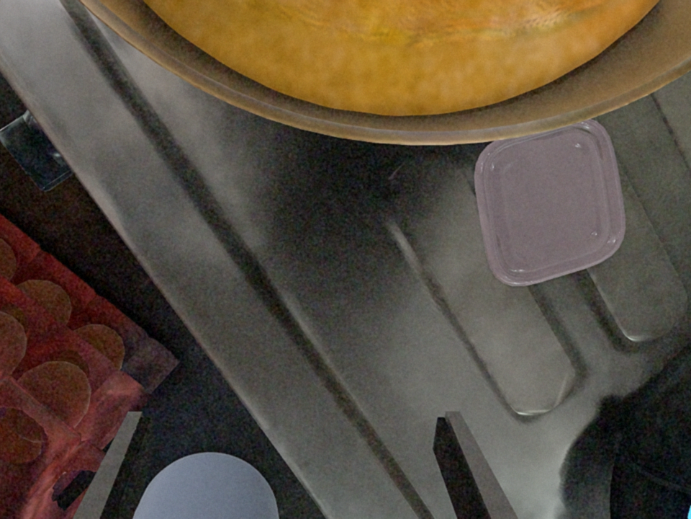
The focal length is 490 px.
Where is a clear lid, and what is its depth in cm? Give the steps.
Pixel: (538, 234)
Endpoints: (480, 220), (621, 188)
Span in pixels = sqrt((621 - 480)^2 + (220 - 188)^2) = 145 px
True span ≈ 7.8 cm
Depth = focal length * true span / span in pixels = 490 * 7.8 / 145 = 26.4 cm
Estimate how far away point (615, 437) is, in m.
0.292
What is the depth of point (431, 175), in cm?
26.1
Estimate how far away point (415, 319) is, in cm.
27.3
